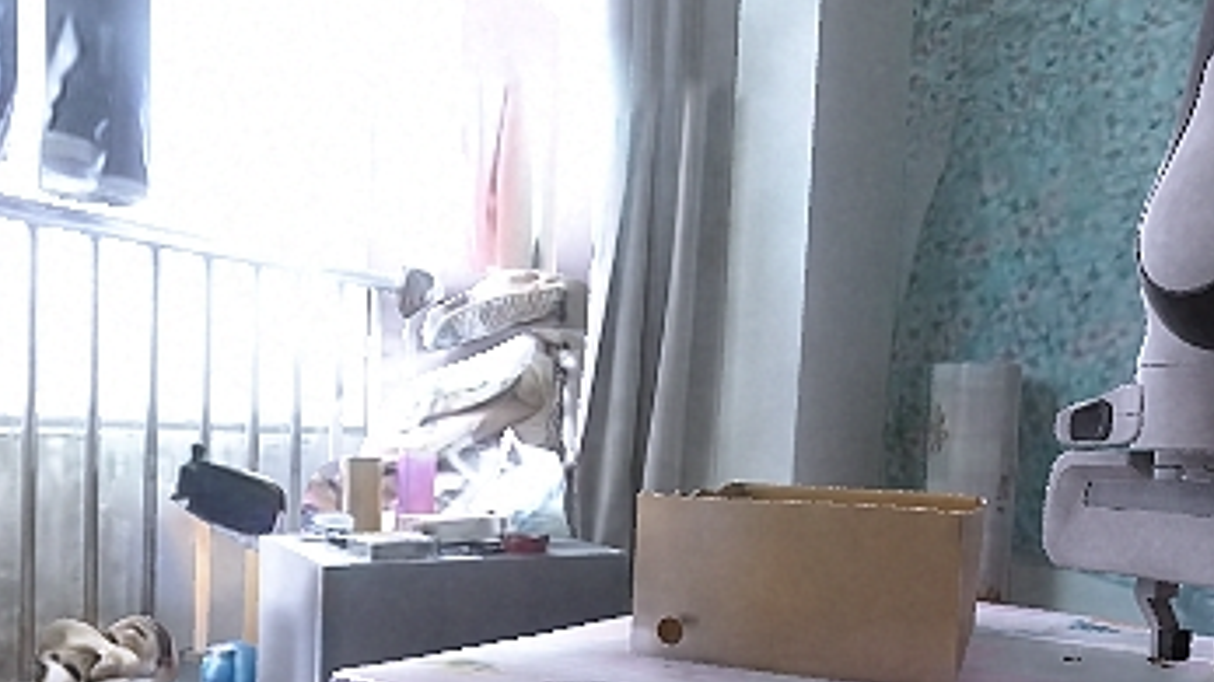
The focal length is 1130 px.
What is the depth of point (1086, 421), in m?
0.669
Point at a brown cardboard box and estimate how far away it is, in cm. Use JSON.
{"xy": [708, 561], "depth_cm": 81.0}
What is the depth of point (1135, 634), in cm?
102.1
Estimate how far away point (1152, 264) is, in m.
0.516
